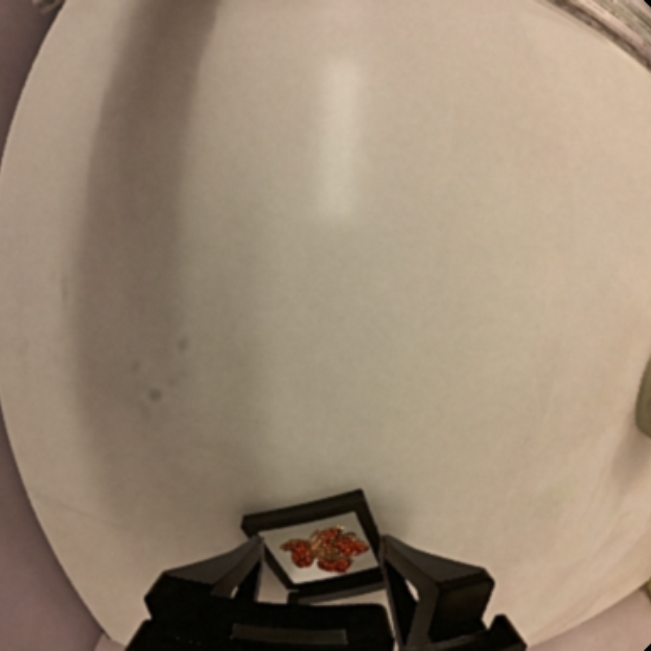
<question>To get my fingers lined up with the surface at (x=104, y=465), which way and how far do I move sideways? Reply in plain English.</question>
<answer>About 13.5 centimeters left, I think.</answer>
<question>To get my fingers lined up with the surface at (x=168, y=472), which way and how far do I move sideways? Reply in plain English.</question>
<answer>About 8.6 centimeters left, I think.</answer>
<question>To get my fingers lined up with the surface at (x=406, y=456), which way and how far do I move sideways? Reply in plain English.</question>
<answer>About 4.3 centimeters right, I think.</answer>
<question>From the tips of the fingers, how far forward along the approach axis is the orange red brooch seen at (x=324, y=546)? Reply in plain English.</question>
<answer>Something like 0.5 centimeters.</answer>
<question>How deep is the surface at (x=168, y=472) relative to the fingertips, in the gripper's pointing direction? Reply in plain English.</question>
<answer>1.5 centimeters from the fingertips.</answer>
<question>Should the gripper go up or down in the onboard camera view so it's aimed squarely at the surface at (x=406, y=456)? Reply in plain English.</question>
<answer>Head up to aim at the surface at (x=406, y=456).</answer>
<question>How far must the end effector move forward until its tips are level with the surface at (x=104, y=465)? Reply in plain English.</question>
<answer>Still 1.6 centimeters.</answer>
